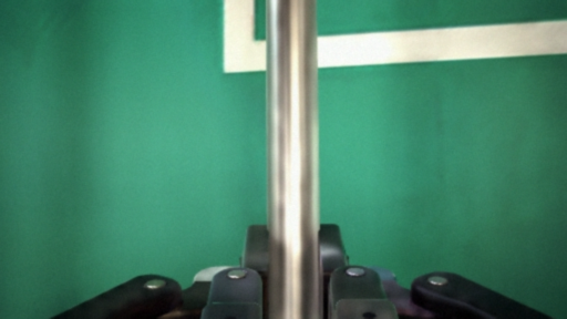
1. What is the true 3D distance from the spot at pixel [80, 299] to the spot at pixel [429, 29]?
~7.4 inches
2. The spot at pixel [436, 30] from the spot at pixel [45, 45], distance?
~7.0 inches
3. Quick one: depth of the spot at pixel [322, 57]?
~10.7 inches
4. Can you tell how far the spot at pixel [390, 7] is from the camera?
~10.6 inches
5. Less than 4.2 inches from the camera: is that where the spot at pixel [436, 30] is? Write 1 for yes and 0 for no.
0
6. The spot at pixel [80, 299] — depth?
~11.0 inches
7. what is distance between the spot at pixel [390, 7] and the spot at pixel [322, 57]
~1.4 inches
